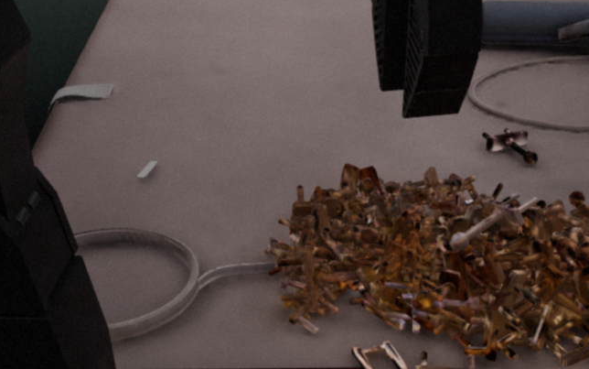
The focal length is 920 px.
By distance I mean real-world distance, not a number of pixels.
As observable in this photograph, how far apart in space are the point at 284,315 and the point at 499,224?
10.6 cm

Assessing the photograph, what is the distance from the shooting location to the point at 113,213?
47.3cm

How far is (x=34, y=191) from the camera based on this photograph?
186 mm

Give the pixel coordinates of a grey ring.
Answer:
(178, 302)

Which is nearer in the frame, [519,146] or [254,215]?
[254,215]

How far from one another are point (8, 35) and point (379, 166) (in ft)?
1.21

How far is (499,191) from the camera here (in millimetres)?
468

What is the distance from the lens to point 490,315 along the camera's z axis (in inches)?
13.93

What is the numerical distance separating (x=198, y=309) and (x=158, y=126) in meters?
0.21

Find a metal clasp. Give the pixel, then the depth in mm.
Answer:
[519, 138], 536 mm

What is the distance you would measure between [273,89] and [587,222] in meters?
0.28

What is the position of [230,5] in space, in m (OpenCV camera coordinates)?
(-0.058, -0.161, 0.829)

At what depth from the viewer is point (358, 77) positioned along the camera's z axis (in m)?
0.65

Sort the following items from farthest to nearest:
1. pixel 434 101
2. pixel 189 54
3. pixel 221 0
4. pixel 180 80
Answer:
pixel 221 0, pixel 189 54, pixel 180 80, pixel 434 101

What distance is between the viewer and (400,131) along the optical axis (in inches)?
22.17

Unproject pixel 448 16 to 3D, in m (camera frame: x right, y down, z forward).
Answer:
(0.067, -0.073, 0.399)

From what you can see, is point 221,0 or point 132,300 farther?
point 221,0

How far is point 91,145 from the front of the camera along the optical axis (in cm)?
55.2

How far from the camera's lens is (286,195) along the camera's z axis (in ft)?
1.60
